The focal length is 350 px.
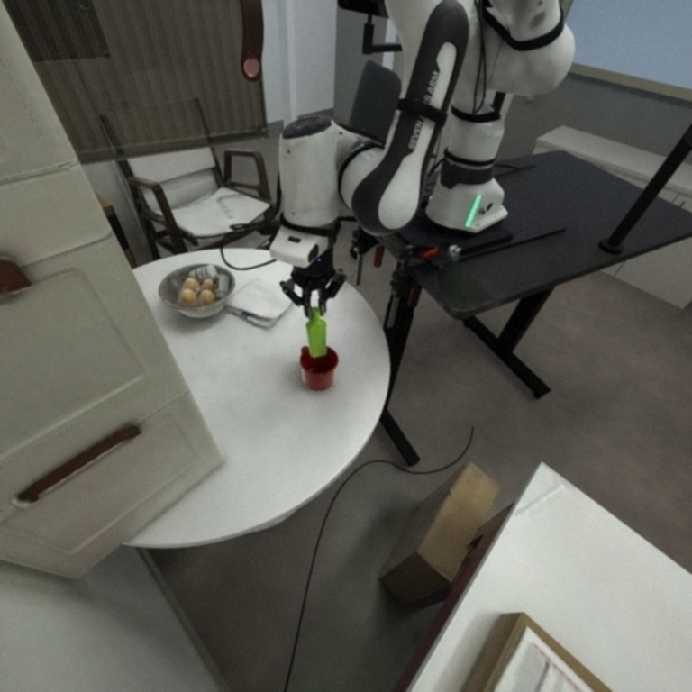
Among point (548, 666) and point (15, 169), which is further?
point (548, 666)

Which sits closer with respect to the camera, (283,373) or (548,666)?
(548,666)

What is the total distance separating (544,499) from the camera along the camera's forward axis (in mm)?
718

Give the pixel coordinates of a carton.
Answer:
(415, 565)

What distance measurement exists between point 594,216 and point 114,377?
4.254 feet

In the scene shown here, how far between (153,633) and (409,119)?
1.144 meters

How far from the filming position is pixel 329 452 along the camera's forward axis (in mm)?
760

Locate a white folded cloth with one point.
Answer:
(259,302)

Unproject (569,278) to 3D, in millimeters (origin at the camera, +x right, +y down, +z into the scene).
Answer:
(562, -168, 884)

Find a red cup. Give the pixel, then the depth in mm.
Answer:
(324, 366), 903 mm

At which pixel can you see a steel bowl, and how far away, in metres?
(170, 295), 0.981 metres

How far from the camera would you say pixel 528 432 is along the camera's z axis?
1.664 meters

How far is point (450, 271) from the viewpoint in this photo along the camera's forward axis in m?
0.846

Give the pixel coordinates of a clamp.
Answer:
[405,282]

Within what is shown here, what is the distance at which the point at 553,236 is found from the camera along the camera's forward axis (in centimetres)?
98.3

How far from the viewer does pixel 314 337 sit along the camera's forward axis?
756 millimetres

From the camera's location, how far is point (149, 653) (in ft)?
2.379

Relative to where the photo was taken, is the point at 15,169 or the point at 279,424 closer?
the point at 15,169

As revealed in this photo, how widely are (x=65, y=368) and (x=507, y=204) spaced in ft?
3.752

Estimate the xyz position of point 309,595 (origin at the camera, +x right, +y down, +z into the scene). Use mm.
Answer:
(-125, 851, 1204)

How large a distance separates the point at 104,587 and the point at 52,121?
0.885 metres

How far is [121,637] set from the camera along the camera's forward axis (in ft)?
2.177
